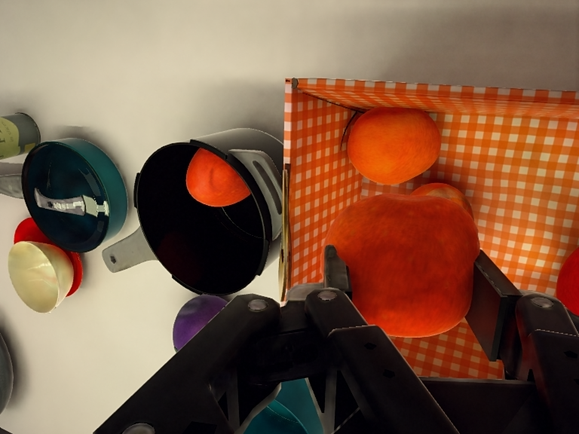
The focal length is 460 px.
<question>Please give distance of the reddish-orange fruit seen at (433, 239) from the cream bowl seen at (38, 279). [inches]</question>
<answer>20.2 inches.</answer>
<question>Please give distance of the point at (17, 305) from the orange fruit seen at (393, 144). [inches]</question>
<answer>21.1 inches.</answer>
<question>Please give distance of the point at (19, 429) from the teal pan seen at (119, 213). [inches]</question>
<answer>18.4 inches.</answer>
